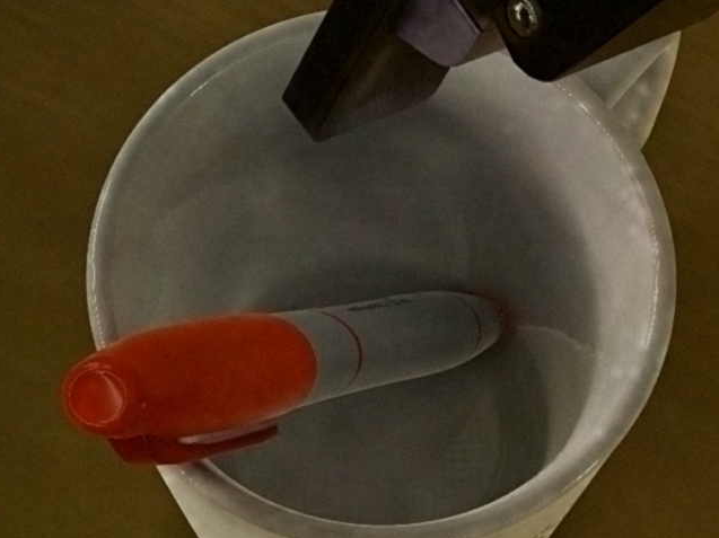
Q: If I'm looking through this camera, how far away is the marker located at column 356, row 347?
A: 535 mm.
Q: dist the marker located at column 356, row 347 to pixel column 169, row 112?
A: 50 mm.
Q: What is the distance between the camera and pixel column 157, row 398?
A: 481 mm.
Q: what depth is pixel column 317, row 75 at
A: 415 mm.
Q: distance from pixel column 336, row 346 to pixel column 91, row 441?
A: 92 mm.
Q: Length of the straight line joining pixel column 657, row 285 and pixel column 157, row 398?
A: 90 mm.
